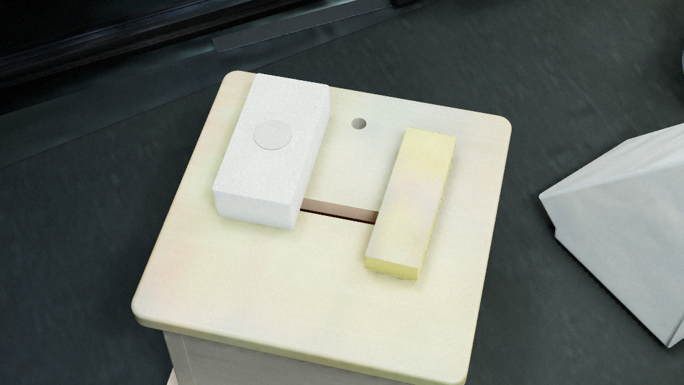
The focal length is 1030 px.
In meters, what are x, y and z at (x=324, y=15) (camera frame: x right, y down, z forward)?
(-0.012, -0.123, 0.712)

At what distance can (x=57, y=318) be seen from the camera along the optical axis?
1.883 feet

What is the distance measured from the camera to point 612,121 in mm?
653

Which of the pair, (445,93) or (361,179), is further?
(445,93)

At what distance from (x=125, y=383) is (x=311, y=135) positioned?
179mm

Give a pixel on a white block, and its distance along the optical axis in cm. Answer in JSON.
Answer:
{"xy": [270, 140], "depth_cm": 47.7}

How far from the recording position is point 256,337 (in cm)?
44.1

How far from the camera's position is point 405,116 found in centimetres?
51.3

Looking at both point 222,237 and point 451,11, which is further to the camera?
point 451,11

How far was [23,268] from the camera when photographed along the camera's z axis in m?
0.594

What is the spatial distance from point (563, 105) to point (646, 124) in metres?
0.053

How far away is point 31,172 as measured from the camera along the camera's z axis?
635 millimetres

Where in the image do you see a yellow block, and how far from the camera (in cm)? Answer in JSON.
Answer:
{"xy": [405, 208], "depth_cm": 46.5}

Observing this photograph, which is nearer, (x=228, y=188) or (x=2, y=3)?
(x=228, y=188)

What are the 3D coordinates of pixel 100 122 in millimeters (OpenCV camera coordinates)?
(-155, -45, 659)

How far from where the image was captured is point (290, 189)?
0.461 m

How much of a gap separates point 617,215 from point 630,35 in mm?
212

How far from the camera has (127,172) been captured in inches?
24.96

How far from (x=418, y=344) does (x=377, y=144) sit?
111 millimetres
